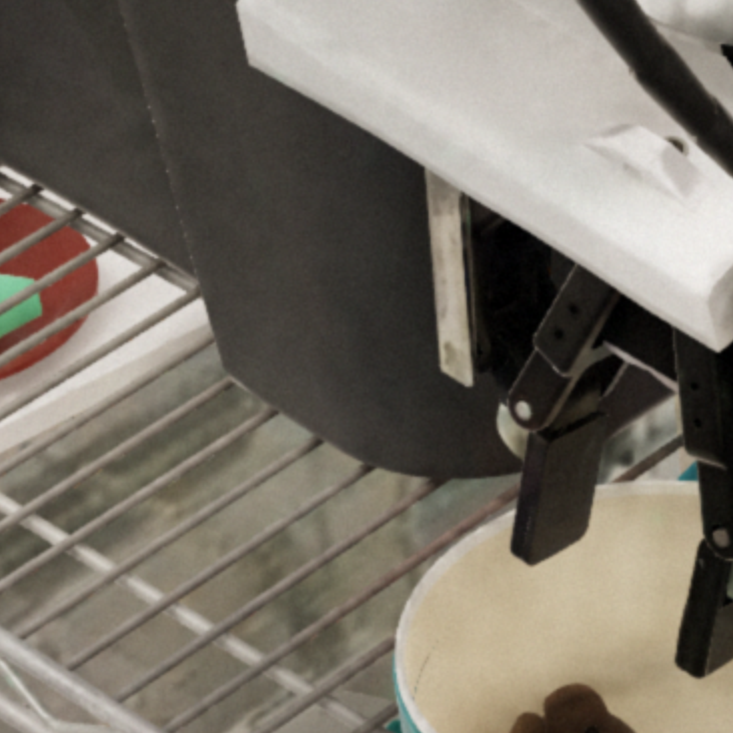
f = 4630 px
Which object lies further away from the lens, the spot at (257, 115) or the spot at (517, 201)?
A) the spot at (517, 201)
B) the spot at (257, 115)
B) the spot at (257, 115)
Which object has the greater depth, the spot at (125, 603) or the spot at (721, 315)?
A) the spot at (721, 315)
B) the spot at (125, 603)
B) the spot at (125, 603)
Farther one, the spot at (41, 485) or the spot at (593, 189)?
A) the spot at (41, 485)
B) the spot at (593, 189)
A) the spot at (41, 485)
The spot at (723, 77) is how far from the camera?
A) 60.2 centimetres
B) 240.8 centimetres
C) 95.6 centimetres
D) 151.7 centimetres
C) 95.6 centimetres
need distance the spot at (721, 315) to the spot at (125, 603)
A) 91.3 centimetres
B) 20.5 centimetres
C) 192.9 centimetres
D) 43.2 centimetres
A) 91.3 centimetres
